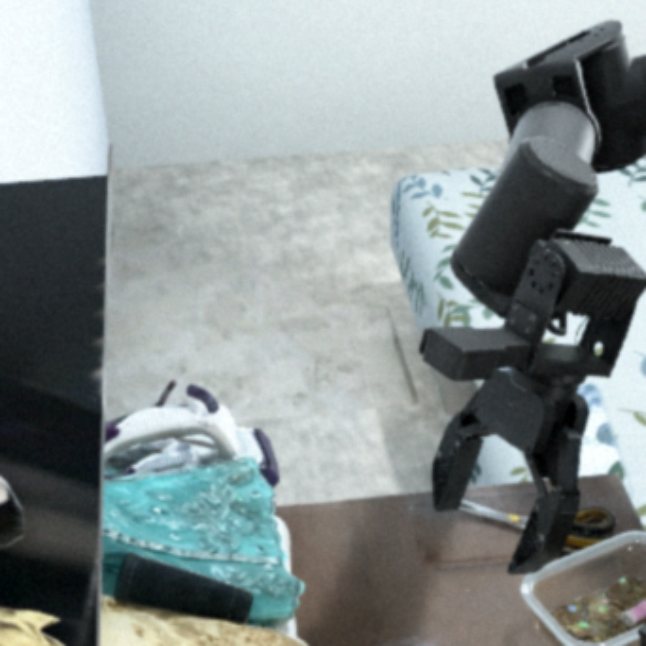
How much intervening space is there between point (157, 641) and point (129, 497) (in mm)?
190

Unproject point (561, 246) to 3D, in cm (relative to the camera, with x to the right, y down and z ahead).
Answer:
(17.9, -5.7, 96.2)

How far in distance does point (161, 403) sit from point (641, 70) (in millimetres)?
552

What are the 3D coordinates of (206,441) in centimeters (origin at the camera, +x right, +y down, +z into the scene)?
(-11.2, 11.4, 122.2)

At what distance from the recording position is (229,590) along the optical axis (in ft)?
3.516

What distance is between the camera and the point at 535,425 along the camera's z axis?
985mm

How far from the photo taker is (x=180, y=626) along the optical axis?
3.499 feet

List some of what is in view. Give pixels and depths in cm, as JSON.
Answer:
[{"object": "black thread cone", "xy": [191, 597], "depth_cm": 106.6}]

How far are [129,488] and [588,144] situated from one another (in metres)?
0.531

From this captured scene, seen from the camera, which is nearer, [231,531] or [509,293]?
[509,293]

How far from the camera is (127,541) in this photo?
3.742ft

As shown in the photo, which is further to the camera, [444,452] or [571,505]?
[444,452]

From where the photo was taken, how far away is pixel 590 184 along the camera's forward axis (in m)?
1.009

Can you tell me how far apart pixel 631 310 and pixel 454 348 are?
0.174 m

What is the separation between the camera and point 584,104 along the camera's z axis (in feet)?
3.898

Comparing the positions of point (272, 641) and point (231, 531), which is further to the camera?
point (231, 531)

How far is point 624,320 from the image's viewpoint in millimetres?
1013

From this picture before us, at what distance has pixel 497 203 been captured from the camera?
3.370 feet
